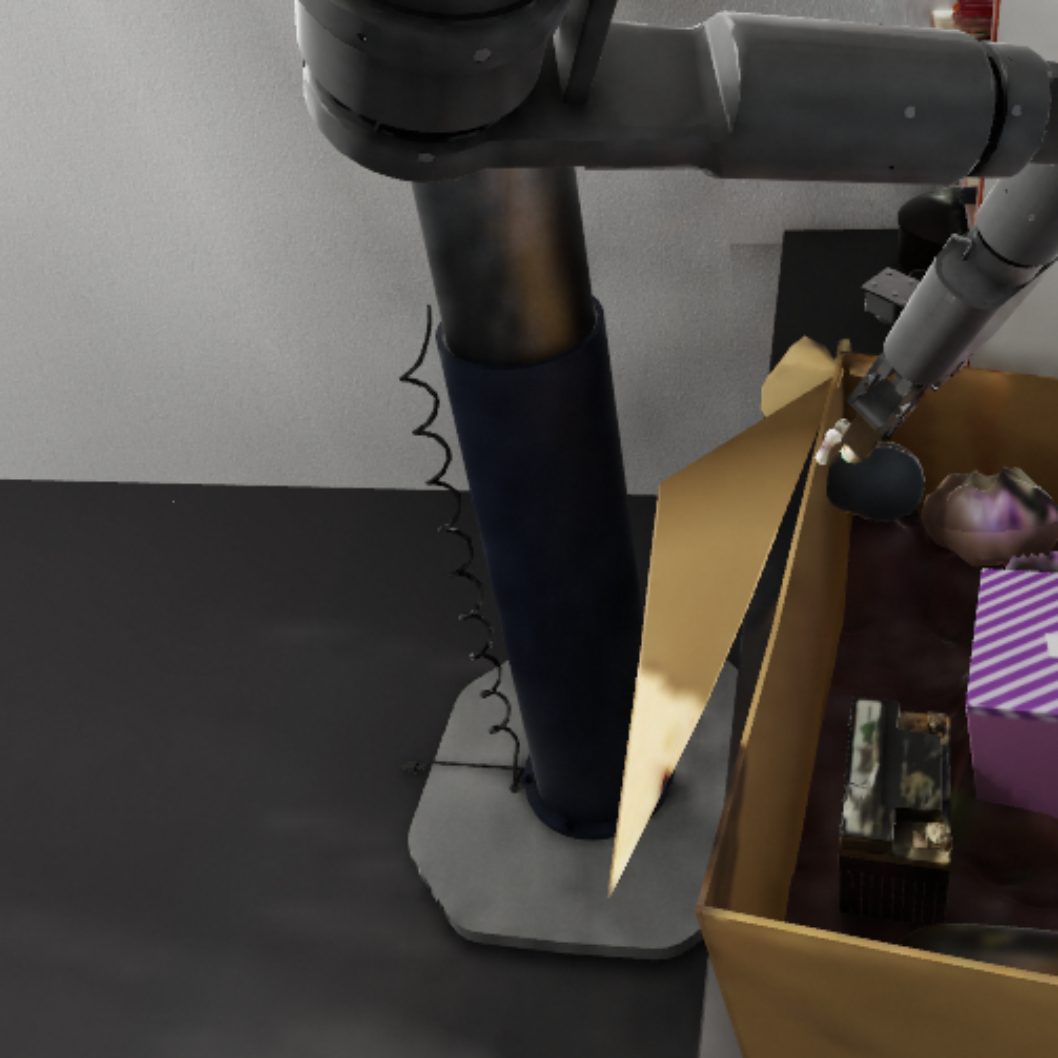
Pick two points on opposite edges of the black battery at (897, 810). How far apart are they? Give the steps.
Actual size ≈ 7.3 cm
Edges: (841, 806), (950, 815)
Size in pixels = sqrt((950 - 841)^2 + (815 - 806)^2) = 109 px
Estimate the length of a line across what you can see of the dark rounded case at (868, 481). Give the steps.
Actual size ≈ 8.2 cm
Edges: (826, 481), (922, 481)
Size in pixels = 922 - 826 = 96 px
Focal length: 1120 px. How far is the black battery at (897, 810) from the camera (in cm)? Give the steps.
Depth = focal length * actual size / size in pixels = 1120 * 7.3 / 109 = 75.0 cm
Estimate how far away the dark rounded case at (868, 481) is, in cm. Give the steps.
Depth = focal length * actual size / size in pixels = 1120 * 8.2 / 96 = 95.7 cm
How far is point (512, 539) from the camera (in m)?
1.235
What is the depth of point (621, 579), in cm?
131.5
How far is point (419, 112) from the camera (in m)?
0.336
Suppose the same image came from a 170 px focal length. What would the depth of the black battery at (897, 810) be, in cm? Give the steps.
Depth = focal length * actual size / size in pixels = 170 * 7.3 / 109 = 11.4 cm
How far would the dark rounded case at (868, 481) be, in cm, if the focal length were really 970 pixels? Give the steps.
Depth = focal length * actual size / size in pixels = 970 * 8.2 / 96 = 82.9 cm
